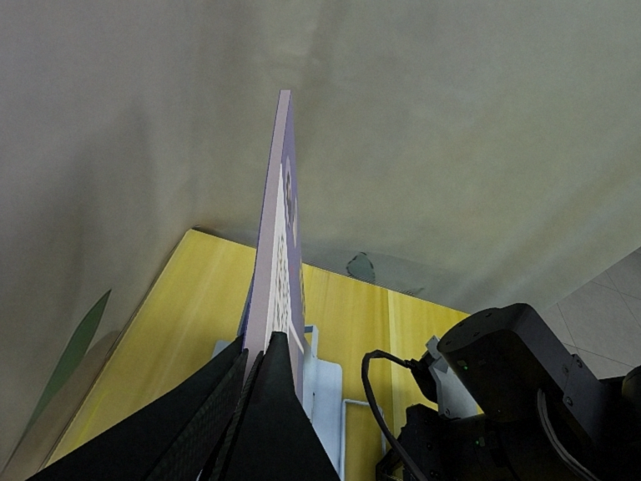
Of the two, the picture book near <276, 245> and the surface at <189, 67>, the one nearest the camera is the picture book near <276, 245>.
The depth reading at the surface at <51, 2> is 14 centimeters.
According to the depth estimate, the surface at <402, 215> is 54 centimeters from the camera.
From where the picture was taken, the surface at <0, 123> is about 14 centimeters away.
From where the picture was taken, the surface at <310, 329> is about 39 centimeters away.
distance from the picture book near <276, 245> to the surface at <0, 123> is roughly 13 centimeters
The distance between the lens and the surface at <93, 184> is 22 centimeters.
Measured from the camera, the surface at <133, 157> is 26 centimeters away.
